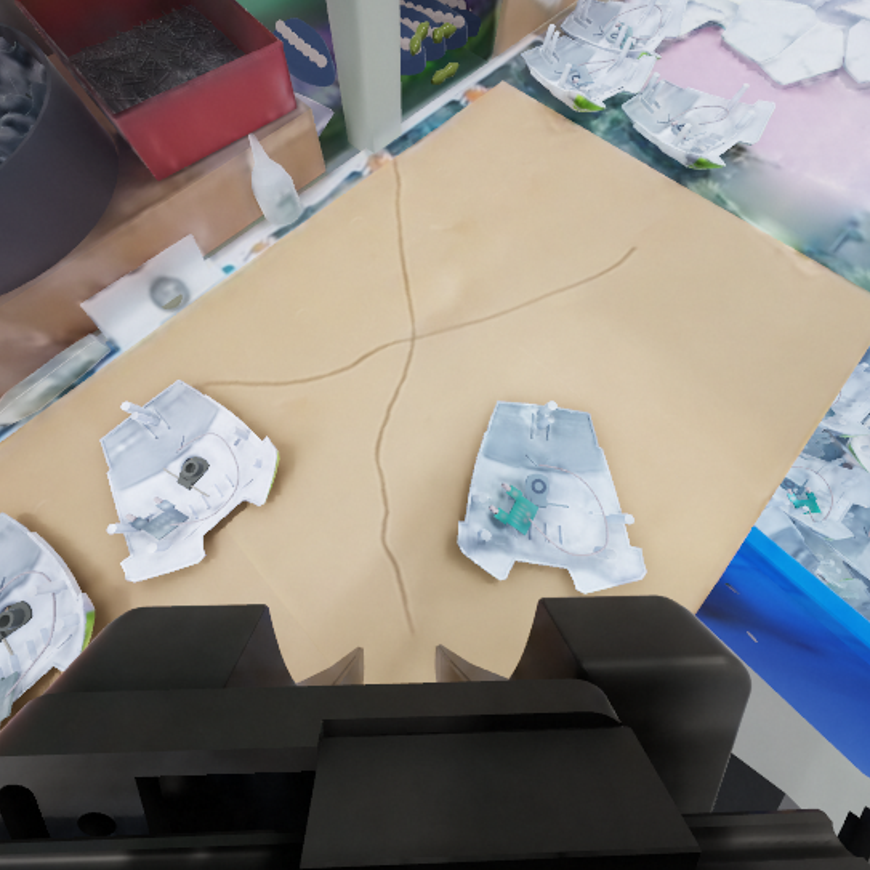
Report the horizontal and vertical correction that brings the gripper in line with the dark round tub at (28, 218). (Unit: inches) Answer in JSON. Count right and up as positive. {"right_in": -8.9, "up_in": 7.5}
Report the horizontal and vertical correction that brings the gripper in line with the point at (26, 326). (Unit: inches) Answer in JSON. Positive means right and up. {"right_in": -10.4, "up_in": 4.9}
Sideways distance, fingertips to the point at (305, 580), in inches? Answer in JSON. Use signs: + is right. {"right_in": -2.3}
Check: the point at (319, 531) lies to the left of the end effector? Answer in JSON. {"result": true}
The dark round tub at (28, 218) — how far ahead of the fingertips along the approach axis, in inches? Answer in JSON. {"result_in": 5.0}
